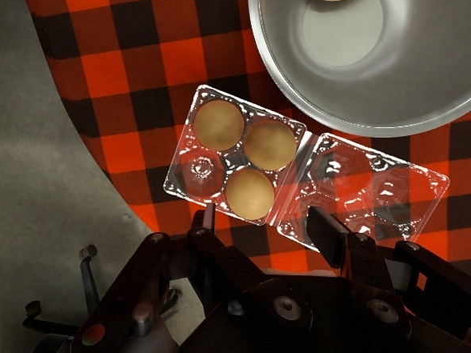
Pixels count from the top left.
- Fingertips to the egg at pixel (256, 198): how far?
- 2.2 cm
- if the hand moves 7.7 cm straight ahead, does it still fall short of pixel (272, 42)
(yes/no)
- no
- Side of pixel (272, 42) with respect to the end effector: left or right?
- right
- pointing at pixel (404, 158): required horizontal and vertical move
- right 16.8 cm, up 2.2 cm
- How far is pixel (404, 158) beyond where the jaws currently end, along the gripper axis?
- 8.6 cm
